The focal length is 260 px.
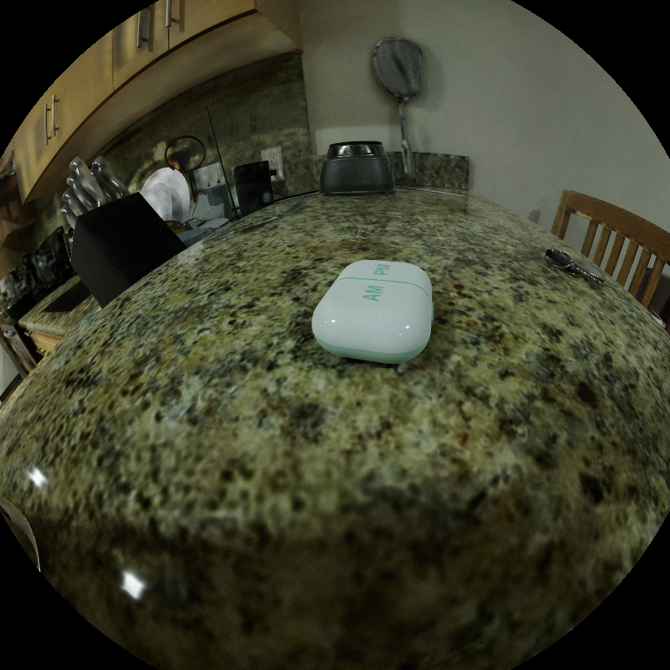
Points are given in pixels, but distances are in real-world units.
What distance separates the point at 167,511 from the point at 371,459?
0.203ft

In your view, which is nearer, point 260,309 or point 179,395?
point 179,395

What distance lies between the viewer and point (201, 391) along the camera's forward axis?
0.09 m

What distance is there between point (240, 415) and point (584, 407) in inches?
4.97

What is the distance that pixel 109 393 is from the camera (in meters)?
0.09

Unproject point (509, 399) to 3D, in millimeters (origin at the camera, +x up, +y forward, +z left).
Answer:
(-22, 74, -60)

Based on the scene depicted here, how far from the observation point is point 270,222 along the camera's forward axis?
1.061ft

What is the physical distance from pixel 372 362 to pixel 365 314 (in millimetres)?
21

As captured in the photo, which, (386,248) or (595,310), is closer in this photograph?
(595,310)

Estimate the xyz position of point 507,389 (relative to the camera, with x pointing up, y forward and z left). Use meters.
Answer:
(-0.019, 0.077, -0.061)

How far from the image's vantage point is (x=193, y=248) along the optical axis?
0.28 metres

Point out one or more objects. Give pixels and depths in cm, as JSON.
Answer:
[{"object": "white case", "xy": [380, 293], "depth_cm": 9.2}, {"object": "grey long handled swatter", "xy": [406, 81], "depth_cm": 44.5}, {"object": "knife block", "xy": [99, 256], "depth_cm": 22.9}, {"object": "wooden chair", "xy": [598, 213], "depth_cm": 37.4}]

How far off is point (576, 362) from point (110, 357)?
0.794ft

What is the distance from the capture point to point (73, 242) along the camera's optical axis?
0.22 m

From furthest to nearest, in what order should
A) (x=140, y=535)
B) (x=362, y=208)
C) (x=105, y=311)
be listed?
(x=362, y=208), (x=105, y=311), (x=140, y=535)

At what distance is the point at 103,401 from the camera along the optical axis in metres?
0.09

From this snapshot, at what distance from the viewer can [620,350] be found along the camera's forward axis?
3.10 inches

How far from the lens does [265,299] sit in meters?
0.14
